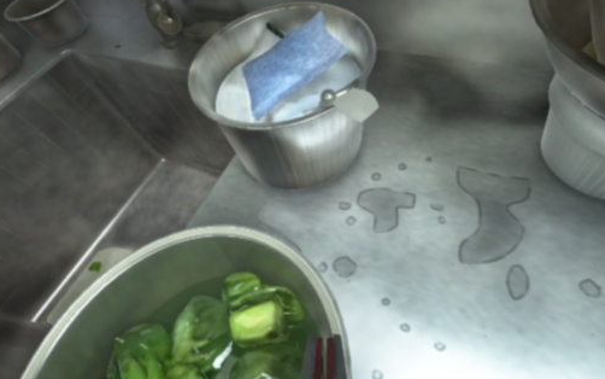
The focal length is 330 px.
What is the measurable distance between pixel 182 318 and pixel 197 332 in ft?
0.04

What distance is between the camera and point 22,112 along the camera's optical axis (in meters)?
0.68

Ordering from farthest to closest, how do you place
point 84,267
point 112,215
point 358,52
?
point 112,215 → point 84,267 → point 358,52

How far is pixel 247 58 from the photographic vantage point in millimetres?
421

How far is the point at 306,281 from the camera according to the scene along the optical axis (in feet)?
0.56

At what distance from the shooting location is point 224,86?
0.40 meters

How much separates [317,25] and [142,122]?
66.6 cm

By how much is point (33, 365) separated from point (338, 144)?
0.900ft

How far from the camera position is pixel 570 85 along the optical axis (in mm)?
229

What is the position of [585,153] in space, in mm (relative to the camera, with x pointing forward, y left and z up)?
(275, -257, 32)

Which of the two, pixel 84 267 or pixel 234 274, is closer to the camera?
pixel 234 274

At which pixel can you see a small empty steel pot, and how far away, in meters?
(37, 6), 0.755 meters

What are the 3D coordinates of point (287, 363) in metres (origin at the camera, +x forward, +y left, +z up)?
(0.183, 0.007, -0.098)

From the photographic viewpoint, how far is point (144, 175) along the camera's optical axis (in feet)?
3.13

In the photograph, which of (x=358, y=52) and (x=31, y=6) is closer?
(x=358, y=52)

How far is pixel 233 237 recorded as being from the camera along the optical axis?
0.20 m

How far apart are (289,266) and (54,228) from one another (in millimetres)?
813

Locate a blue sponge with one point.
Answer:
[309, 56]

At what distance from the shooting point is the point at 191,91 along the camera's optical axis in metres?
0.34
